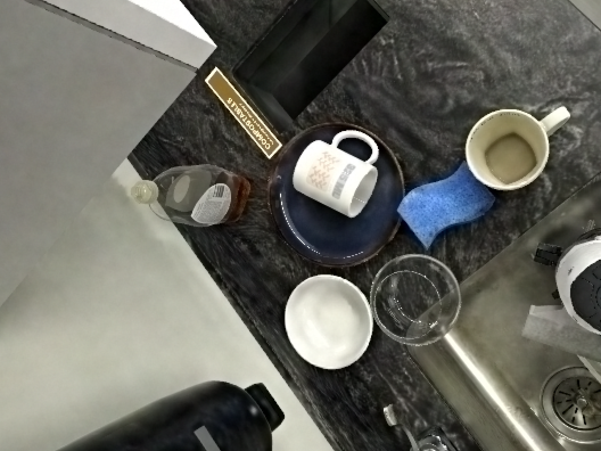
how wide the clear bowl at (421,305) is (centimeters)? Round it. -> Somewhere near 12 cm.
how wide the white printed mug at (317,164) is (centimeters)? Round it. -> Somewhere near 12 cm.
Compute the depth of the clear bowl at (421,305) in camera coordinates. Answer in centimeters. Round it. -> 73 cm from the camera.
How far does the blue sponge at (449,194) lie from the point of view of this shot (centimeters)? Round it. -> The camera is 68 cm from the blue sponge at (449,194).
